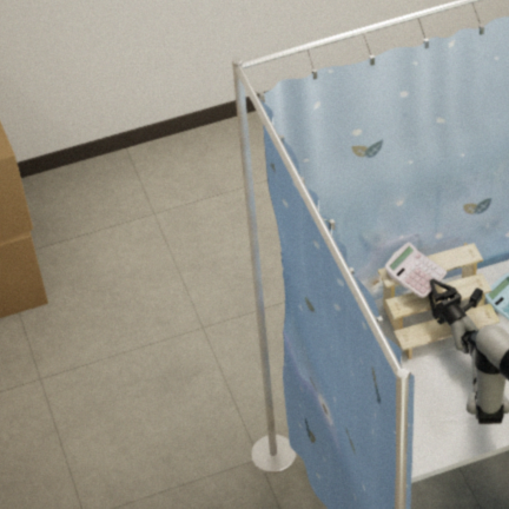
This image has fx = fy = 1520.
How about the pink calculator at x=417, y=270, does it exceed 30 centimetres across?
no

